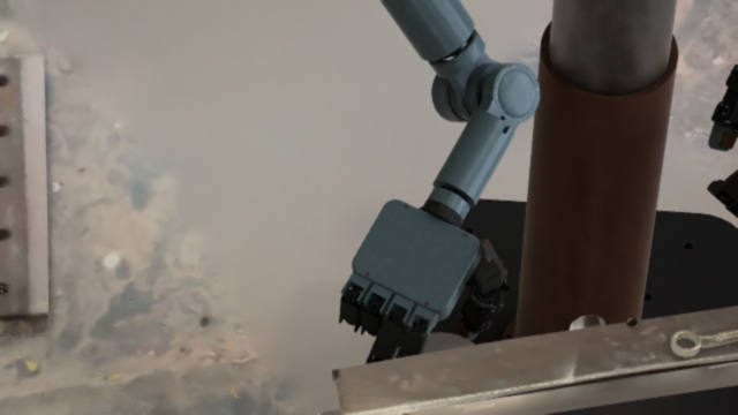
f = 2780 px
<question>Which object, point 438,251 or point 2,146, has more distance to the camera?</question>
<answer>Point 2,146.</answer>
<question>Is the distance from the camera to the thin ring spanner at pixel 700,339 smaller than the distance from the camera to point 721,228?</question>
<answer>Yes.</answer>
<question>Tell me how far it is between the thin ring spanner at pixel 700,339 and point 721,228. [meters]</question>
<answer>1.07m.</answer>
<question>Compute the norm of the vector from point 504,414 to point 469,194. [meters]</question>
<answer>0.24m.</answer>
<question>I'm wondering how far point 496,123 is from point 581,48. [meters]</question>
<answer>0.31m.</answer>
<question>Depth of point 496,123 from the viewer, in meters?</question>
<answer>2.80m.</answer>
